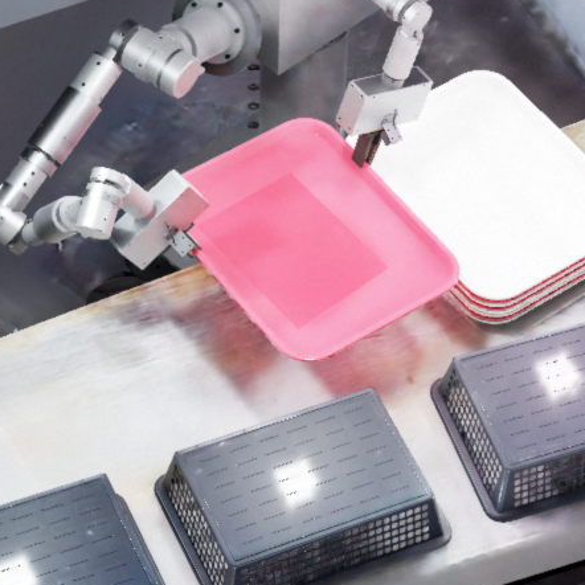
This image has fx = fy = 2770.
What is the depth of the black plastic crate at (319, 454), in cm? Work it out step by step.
True span ≈ 38.1 cm
Edge pixels: (180, 546), (415, 461)
Span in the image = √((415 - 180)² + (546 - 461)²) = 250 px
Depth = focal length · true span / span in the image = 2770 · 38.1 / 250 = 422.1 cm
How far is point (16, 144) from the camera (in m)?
5.77
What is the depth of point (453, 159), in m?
4.73
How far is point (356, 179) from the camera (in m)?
4.60
